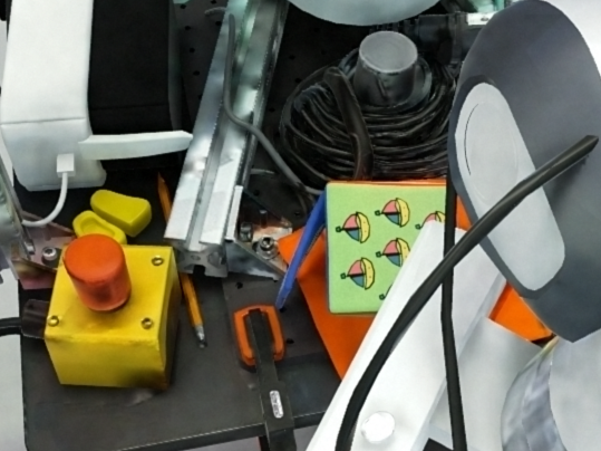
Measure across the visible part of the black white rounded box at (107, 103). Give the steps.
Physical size ≈ 13.2 cm
Endpoints: (0, 103), (181, 103)
Size in pixels = 181 − 0 = 181 px
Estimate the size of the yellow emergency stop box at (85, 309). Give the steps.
Physical size ≈ 10.0 cm
Endpoints: (28, 301), (178, 322)
Size in pixels = √((178 − 28)² + (322 − 301)²) = 151 px
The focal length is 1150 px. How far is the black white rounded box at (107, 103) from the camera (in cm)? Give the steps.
Depth = focal length × physical size / size in pixels = 1150 × 13.2 / 181 = 83.9 cm
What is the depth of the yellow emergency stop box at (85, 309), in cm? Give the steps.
Depth = focal length × physical size / size in pixels = 1150 × 10.0 / 151 = 76.2 cm
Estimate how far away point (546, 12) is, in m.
0.357
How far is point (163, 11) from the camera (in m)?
0.841
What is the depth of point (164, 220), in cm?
83.0
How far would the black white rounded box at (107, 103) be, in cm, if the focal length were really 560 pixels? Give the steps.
Depth = focal length × physical size / size in pixels = 560 × 13.2 / 181 = 40.8 cm
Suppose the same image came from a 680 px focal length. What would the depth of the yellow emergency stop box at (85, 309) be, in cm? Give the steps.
Depth = focal length × physical size / size in pixels = 680 × 10.0 / 151 = 45.0 cm
